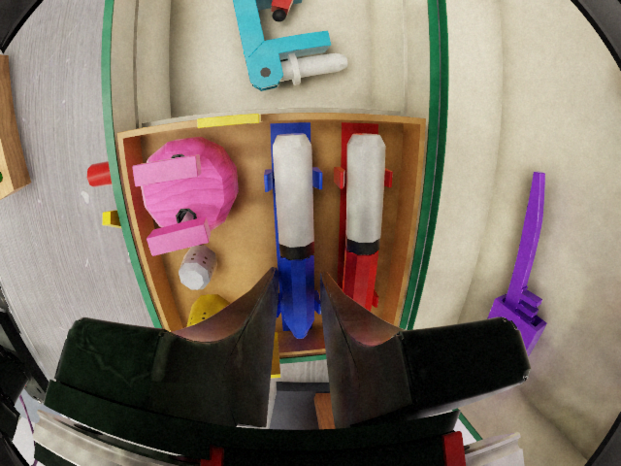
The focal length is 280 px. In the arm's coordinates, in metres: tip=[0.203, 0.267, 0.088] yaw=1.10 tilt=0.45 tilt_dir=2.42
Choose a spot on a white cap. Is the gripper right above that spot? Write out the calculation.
White cap: at (358, 211)
Going straight down, the gripper lands at: (294, 259)
Gap right in the image: about 0.029 m
Gap up in the image: about 0.031 m
Image right, in the arm's axes = (cos(yaw), sin(yaw)) = (cos(1.10), sin(1.10)) = (0.454, 0.891)
Image up, in the arm's axes = (-sin(yaw), cos(yaw)) = (-0.891, 0.454)
Move = gap right * image right + gap up * image up = 0.029 * (0.454, 0.891) + 0.031 * (-0.891, 0.454) = (-0.014, 0.040) m
Goal = tip + move = (0.203, 0.267) + (-0.014, 0.040) = (0.189, 0.307) m
Length of the move = sqrt((-0.014)^2 + 0.040^2) = 0.042 m
Lined up (within 0.02 m)? 0.042 >= 0.02, so no
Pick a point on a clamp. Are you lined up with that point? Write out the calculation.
Clamp: at (278, 49)
Going straight down, the gripper lands at: (294, 259)
Gap right in the image: about -0.004 m
Gap up in the image: about 0.116 m
Image right, in the arm's axes = (cos(yaw), sin(yaw)) = (cos(1.10), sin(1.10)) = (0.454, 0.891)
Image up, in the arm's axes = (-sin(yaw), cos(yaw)) = (-0.891, 0.454)
Move = gap right * image right + gap up * image up = -0.004 * (0.454, 0.891) + 0.116 * (-0.891, 0.454) = (-0.105, 0.049) m
Goal = tip + move = (0.203, 0.267) + (-0.105, 0.049) = (0.098, 0.316) m
Length of the move = sqrt((-0.105)^2 + 0.049^2) = 0.116 m
Lined up (within 0.02 m)? 0.116 >= 0.02, so no
